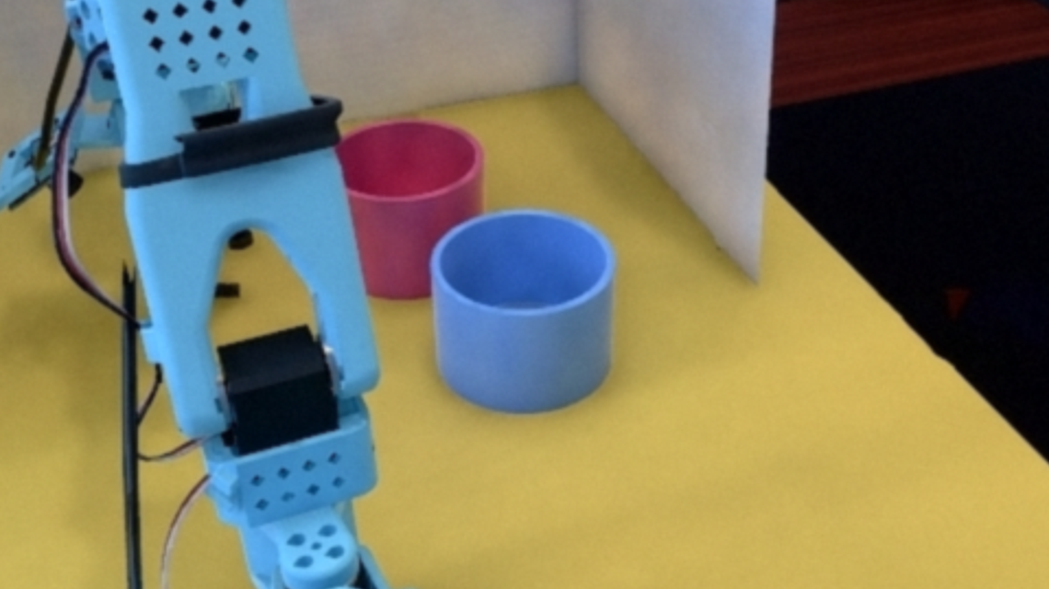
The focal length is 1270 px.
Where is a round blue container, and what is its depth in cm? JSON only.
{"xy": [537, 344], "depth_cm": 53.2}
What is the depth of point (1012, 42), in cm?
85.2
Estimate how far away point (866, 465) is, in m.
0.52
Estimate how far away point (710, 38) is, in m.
0.61
